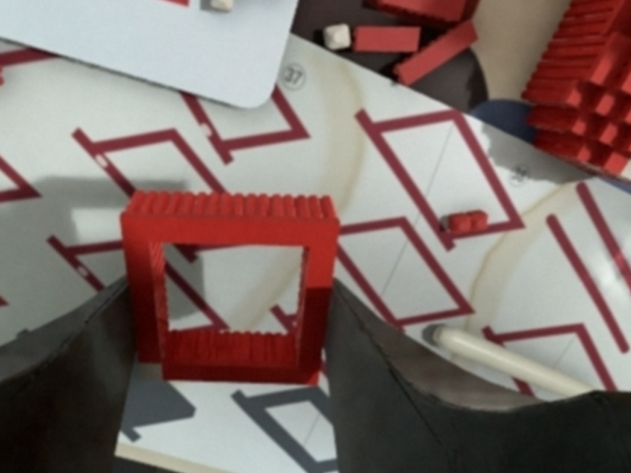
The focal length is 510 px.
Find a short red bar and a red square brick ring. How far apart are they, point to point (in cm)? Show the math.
Short red bar: pixel (433, 56), depth ≈ 17.7 cm
Red square brick ring: pixel (301, 358), depth ≈ 15.3 cm
Difference in the image plane ≈ 11.3 cm
Depth difference = 17.7 − 15.3 = 2.4 cm
Distance = √(difference in the image plane² + depth difference²) = √(11.3² + 2.4²) = 11.6 cm
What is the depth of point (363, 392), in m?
0.106
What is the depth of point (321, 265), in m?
0.134
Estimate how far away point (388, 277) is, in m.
0.217
